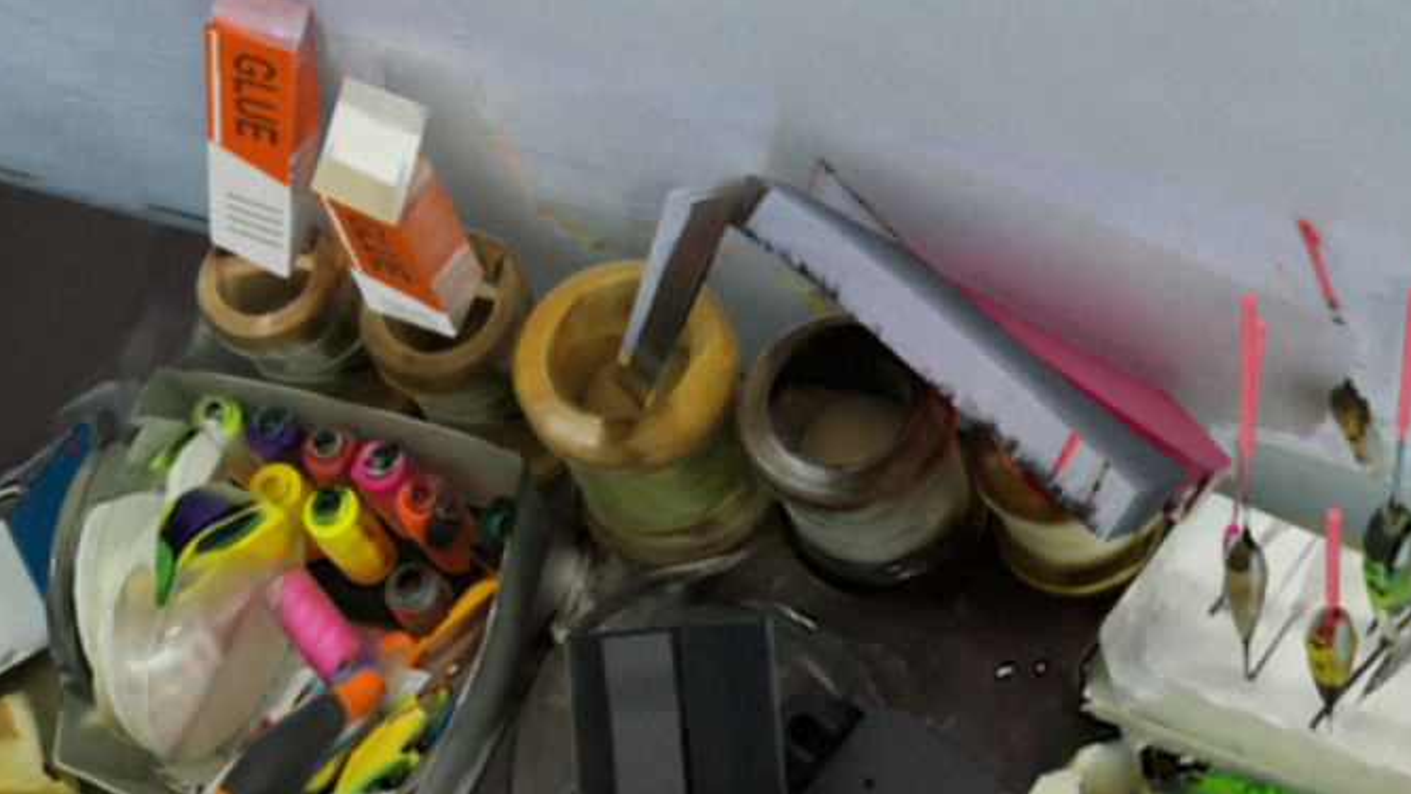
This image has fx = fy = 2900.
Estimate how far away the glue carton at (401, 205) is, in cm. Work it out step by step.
Physical span ~ 4.3 cm
Edges: (332, 229), (444, 191)
Span in the image = sqrt((444 - 332)**2 + (229 - 191)**2) = 118 px
Distance = focal length * physical span / span in the image = 2900 * 4.3 / 118 = 105.7 cm
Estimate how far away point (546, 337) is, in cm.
105.5
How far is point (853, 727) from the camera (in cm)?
84.2
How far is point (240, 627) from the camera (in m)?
1.112
